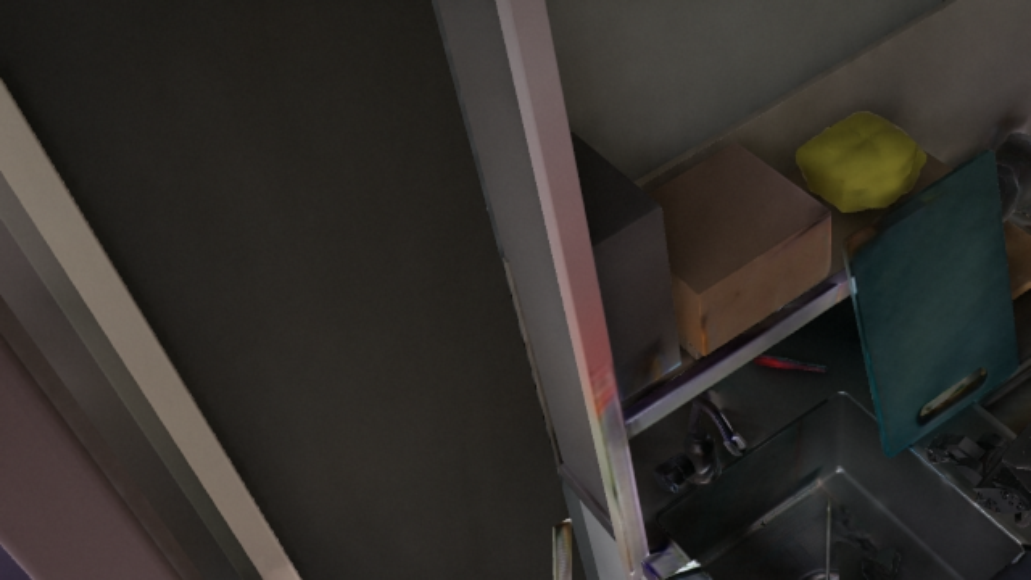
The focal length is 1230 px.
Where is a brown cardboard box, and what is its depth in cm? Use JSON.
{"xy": [733, 198], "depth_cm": 148.2}
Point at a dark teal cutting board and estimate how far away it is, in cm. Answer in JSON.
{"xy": [943, 255], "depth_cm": 158.3}
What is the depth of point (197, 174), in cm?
118.5
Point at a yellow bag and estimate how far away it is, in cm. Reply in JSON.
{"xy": [881, 163], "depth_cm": 155.1}
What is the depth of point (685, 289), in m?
1.409
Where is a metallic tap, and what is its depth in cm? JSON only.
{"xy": [704, 455], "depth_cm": 167.4}
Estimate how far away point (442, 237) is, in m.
1.410
